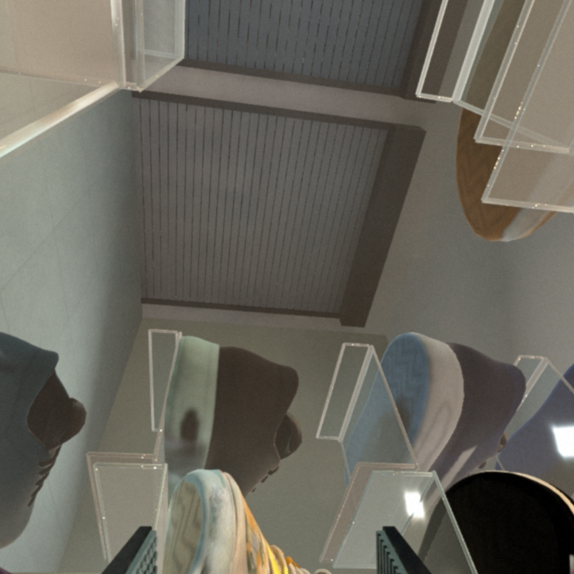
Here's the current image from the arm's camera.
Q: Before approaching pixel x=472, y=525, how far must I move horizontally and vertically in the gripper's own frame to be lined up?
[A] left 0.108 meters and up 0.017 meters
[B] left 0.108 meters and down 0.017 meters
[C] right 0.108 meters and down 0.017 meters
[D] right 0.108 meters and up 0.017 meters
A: [C] right 0.108 meters and down 0.017 meters
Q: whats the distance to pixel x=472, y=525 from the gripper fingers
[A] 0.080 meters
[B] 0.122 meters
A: [B] 0.122 meters
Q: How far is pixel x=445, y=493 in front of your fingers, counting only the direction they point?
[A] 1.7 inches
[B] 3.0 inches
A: [B] 3.0 inches
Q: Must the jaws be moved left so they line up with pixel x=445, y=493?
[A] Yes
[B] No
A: [B] No
